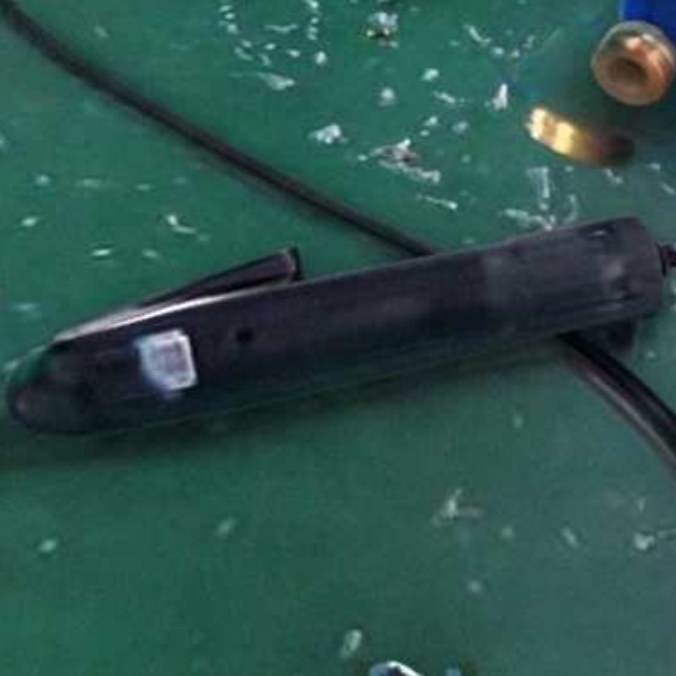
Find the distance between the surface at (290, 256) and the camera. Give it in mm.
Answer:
214
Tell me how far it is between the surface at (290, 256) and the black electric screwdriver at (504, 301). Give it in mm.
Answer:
68
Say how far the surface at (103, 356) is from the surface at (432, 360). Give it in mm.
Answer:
98
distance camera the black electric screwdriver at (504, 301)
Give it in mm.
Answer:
202
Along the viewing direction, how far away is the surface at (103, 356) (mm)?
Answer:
199
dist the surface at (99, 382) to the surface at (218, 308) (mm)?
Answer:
40
